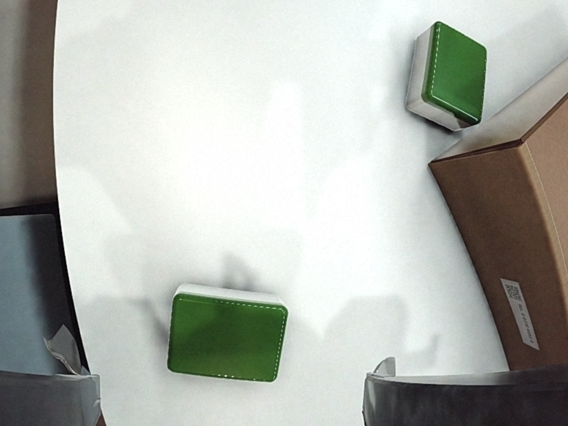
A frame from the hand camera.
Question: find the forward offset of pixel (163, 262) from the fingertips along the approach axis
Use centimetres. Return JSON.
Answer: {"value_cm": 6.5}

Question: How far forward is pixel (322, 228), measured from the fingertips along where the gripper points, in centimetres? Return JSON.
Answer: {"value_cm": 7.0}

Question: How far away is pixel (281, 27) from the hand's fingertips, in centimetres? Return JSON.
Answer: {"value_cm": 14.9}

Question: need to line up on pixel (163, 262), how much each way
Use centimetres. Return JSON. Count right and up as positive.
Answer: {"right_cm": -3.2, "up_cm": 2.7}

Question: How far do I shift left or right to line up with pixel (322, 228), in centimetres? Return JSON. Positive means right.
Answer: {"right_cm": 3.6}

